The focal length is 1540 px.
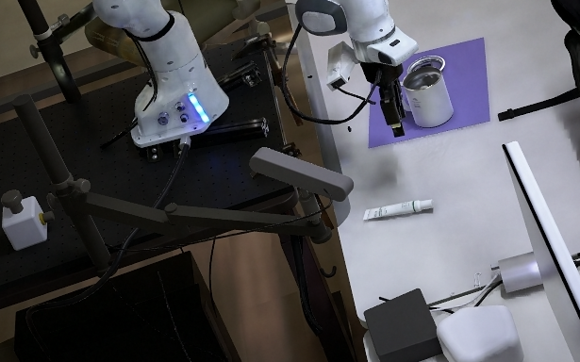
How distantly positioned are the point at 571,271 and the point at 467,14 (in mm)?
1616

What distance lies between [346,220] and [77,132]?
746 mm

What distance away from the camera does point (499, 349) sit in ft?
8.283

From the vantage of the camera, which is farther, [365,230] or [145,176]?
[145,176]

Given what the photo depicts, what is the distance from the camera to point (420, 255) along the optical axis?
9.467 ft

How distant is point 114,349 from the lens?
3.354 meters

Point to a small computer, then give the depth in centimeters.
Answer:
(397, 327), 267.9 centimeters

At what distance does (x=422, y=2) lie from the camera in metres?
3.631

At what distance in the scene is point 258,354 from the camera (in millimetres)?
3938

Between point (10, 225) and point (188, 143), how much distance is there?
404 mm

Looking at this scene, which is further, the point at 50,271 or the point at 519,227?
the point at 50,271

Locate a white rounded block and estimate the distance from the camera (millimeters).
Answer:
[472, 349], 2534 millimeters

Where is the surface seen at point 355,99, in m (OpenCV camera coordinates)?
(0.144, -0.180, 3.388)

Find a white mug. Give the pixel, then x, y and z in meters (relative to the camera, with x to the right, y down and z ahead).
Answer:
(429, 113), at (0.289, -0.140, 3.178)

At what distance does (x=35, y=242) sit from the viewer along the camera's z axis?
3.142m

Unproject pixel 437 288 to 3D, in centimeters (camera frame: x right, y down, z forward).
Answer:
(26.8, 19.6, 279.3)

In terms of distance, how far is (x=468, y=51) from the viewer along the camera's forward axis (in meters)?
3.392

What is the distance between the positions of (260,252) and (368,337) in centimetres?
155.4

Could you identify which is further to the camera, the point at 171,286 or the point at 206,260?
the point at 206,260

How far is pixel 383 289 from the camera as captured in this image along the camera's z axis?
2839mm

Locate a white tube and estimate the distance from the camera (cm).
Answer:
[396,211], 299.2 cm
